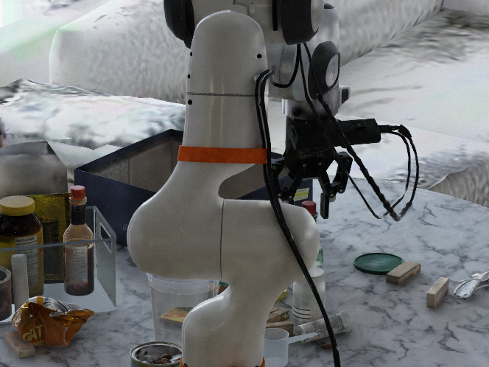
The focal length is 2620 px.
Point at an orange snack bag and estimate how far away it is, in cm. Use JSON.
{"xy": [42, 312], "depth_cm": 398.4}
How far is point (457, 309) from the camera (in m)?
4.212
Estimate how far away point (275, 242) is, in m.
3.462
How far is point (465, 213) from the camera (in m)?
4.615
